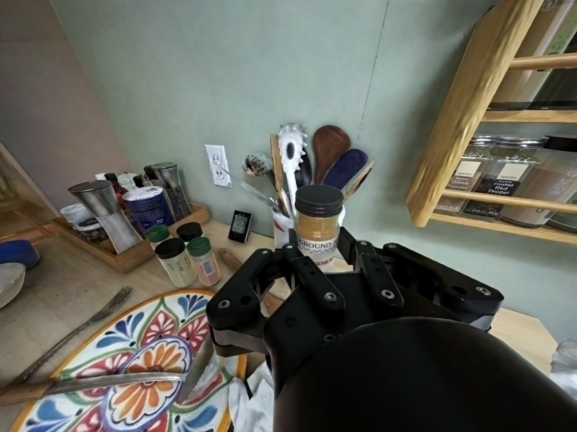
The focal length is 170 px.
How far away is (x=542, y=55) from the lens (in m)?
0.146

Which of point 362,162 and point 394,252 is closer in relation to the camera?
point 394,252

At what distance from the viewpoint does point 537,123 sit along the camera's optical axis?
0.216m

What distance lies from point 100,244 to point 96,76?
1.671 ft

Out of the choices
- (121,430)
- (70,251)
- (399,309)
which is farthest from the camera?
(70,251)

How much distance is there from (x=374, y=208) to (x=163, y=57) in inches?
23.08

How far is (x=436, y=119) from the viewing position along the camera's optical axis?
24.9 cm

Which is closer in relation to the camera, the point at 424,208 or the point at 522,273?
the point at 424,208

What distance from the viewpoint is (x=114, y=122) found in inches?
22.67

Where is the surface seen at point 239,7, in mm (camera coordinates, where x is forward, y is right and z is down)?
(284, -83, -353)

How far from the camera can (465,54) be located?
20.4 cm

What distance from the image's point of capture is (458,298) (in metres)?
0.077

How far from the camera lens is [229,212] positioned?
559 millimetres

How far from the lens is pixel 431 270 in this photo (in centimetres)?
9.7

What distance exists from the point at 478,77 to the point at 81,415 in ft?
1.944

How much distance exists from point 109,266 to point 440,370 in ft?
2.048

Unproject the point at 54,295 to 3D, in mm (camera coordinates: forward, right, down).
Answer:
(355, -494, 167)
